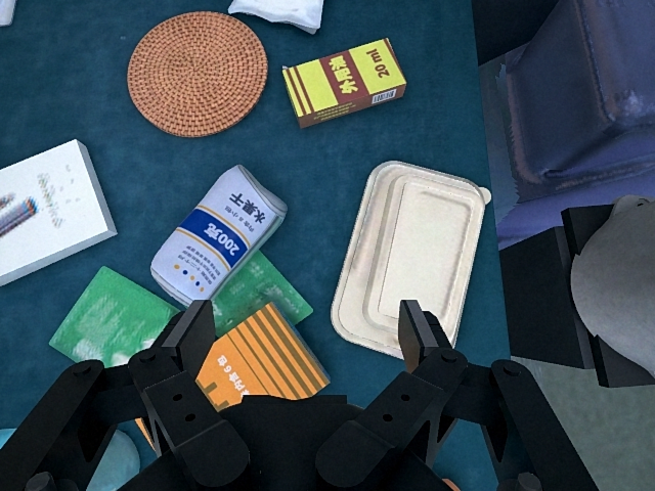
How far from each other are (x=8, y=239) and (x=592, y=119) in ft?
2.037

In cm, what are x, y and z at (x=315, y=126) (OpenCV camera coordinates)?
(-1.3, -13.1, 39.9)

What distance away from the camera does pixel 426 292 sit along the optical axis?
0.332 meters

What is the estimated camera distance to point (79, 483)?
0.331 ft

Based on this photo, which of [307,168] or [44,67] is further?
[44,67]

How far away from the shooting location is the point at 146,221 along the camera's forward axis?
14.94 inches

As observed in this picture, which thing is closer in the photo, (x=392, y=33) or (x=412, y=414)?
(x=412, y=414)

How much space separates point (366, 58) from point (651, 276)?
0.322 m

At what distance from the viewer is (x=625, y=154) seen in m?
0.440

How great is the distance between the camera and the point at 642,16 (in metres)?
0.385

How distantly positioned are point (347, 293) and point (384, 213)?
0.284 ft

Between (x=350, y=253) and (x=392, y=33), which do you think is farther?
(x=392, y=33)

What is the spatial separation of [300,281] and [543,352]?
28.7 cm

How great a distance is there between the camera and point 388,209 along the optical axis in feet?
1.159

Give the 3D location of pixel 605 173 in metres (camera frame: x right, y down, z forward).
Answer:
(0.361, -0.094, 0.472)

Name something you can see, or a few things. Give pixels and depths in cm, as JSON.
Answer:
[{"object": "white box", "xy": [74, 212], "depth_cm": 36.4}, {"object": "coaster", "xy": [181, 58], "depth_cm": 41.1}]

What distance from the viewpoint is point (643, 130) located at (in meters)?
0.383

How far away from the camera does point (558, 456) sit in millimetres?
87
